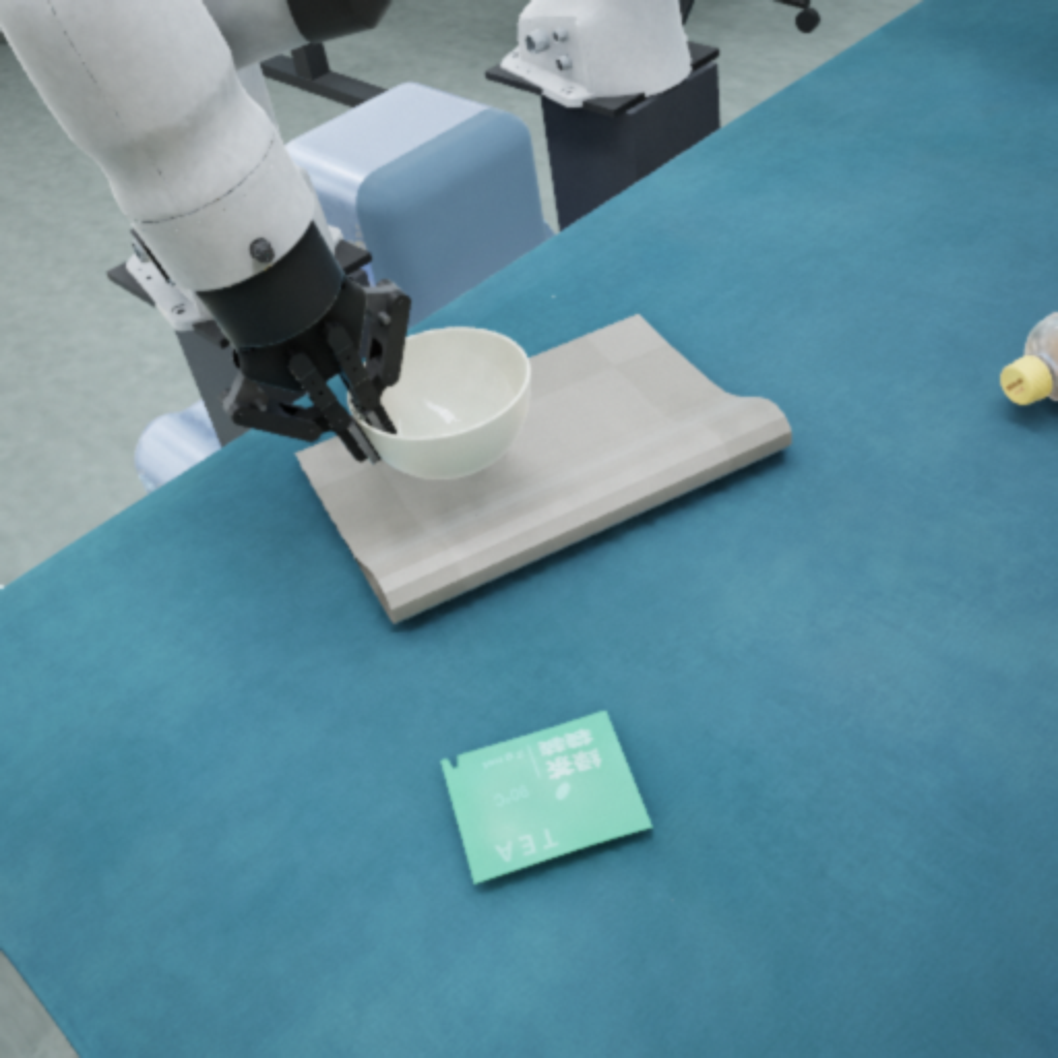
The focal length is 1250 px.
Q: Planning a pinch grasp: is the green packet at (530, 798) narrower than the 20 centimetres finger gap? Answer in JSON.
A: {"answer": true}
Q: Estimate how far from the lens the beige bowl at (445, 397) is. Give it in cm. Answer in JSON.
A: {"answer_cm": 85.0}
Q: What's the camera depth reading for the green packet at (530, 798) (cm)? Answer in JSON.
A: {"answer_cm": 68.8}
